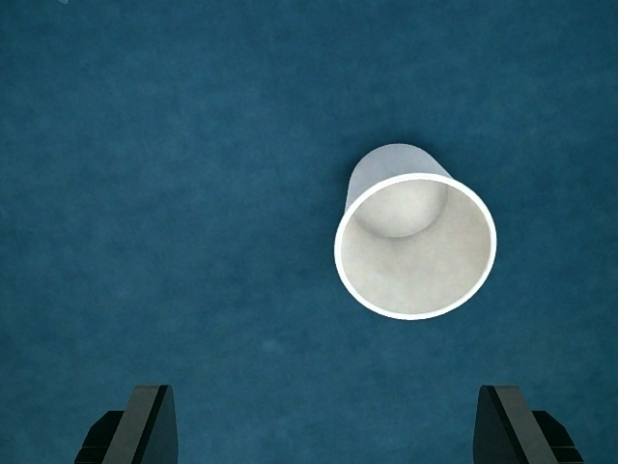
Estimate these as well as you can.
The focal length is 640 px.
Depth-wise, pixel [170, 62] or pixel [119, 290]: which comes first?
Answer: pixel [170, 62]
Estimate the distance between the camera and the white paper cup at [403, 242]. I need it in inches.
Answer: 14.5
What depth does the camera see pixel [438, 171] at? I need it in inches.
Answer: 11.9
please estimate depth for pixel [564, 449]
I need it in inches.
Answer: 4.6
